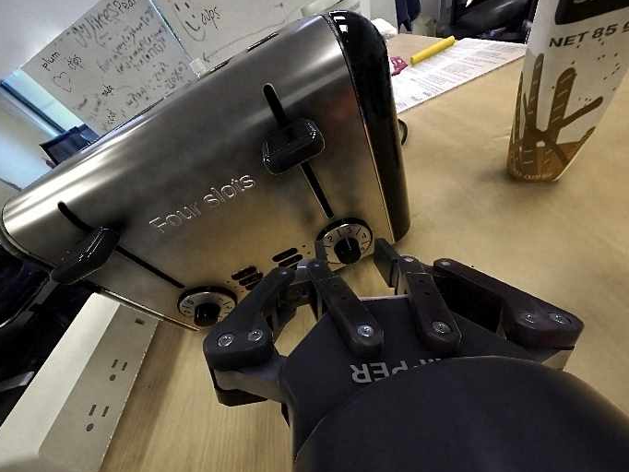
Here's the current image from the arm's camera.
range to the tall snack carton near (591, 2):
12 centimeters
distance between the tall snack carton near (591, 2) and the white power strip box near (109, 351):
47 centimeters
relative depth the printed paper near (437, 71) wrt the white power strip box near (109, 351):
20 centimeters
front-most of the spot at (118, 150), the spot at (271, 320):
the spot at (271, 320)
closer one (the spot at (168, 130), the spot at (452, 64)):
the spot at (168, 130)
